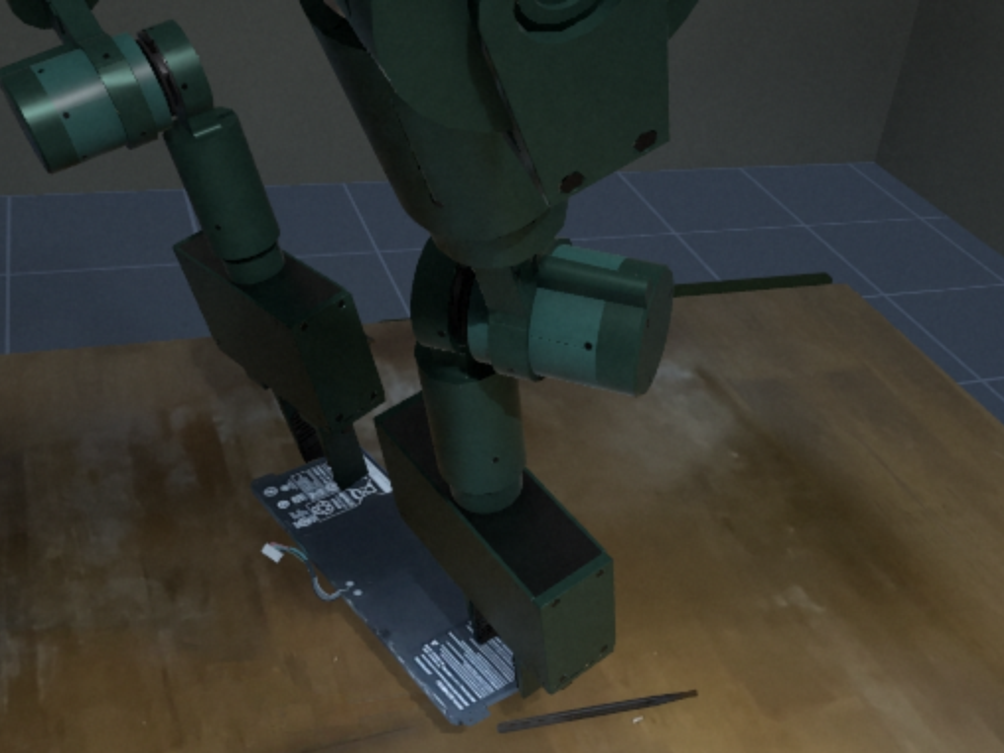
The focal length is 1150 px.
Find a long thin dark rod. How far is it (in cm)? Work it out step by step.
Position in the image: (681, 694)
Edges: (497, 728), (697, 692)
Span in the image = sqrt((697 - 497)^2 + (728 - 692)^2) = 203 px
Actual span: about 14.3 cm
Distance from the camera = focal length * actual span / span in the image = 1150 * 14.3 / 203 = 81.0 cm
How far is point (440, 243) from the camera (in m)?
0.39
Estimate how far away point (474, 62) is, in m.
0.18
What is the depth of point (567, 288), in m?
0.43
